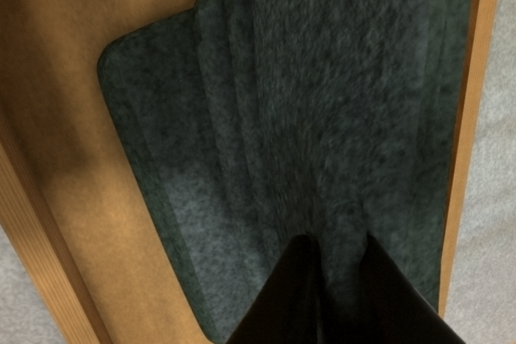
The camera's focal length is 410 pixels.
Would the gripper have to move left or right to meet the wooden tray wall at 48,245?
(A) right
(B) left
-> B
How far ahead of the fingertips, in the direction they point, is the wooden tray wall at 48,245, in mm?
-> 23 mm.
